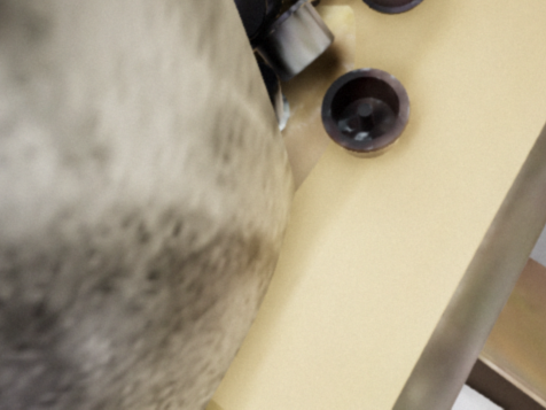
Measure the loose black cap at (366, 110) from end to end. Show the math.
Physical span ≈ 2.1 cm
Opposite edges: (335, 142), (397, 79)
Span in pixels = sqrt((397 - 335)^2 + (142 - 79)^2) = 88 px
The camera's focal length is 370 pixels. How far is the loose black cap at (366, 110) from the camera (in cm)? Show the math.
Distance = focal length * physical span / span in pixels = 370 * 2.1 / 88 = 8.8 cm
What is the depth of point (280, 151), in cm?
7.5
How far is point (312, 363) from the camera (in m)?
0.085
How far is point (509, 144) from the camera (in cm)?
8.9
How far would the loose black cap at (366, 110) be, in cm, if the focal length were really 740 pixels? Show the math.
Distance = focal length * physical span / span in pixels = 740 * 2.1 / 88 = 17.7 cm
